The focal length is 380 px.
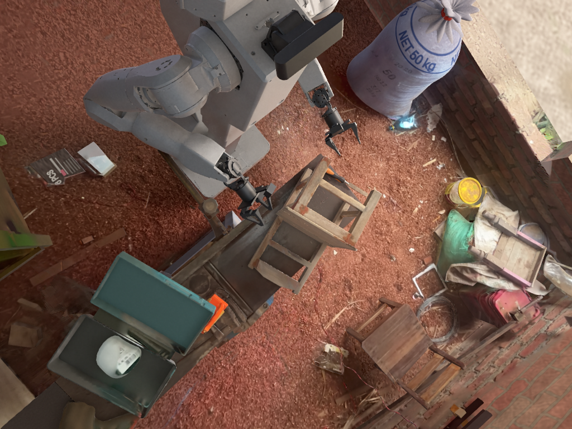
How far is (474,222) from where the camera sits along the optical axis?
255.2cm

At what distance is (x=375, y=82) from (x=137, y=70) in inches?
69.32

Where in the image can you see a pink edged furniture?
[514,256]

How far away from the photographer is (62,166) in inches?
85.88

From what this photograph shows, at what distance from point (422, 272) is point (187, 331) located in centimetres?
183.9

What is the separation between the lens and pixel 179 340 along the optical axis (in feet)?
4.763

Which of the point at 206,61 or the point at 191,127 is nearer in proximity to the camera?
the point at 206,61

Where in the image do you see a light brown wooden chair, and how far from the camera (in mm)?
(305, 222), 1410 mm

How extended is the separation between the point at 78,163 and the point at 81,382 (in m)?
1.320

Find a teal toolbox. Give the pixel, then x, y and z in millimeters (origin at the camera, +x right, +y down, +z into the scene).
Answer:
(141,292), at (-535, 289, 1401)

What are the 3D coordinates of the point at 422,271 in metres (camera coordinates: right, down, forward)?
(0.972, 0.408, 2.694)

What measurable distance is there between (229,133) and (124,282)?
2.228 ft

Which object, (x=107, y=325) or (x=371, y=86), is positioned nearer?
(x=107, y=325)

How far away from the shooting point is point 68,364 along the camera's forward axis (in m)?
1.438

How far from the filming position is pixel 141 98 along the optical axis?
929 mm

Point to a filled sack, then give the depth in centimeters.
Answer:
[383, 88], 234.1 centimeters

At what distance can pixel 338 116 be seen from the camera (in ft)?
4.588

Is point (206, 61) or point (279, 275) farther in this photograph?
point (279, 275)

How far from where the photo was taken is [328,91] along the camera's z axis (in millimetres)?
1377

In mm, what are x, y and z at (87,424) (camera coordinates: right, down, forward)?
(-725, 766, 1382)

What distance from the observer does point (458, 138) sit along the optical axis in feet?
9.007
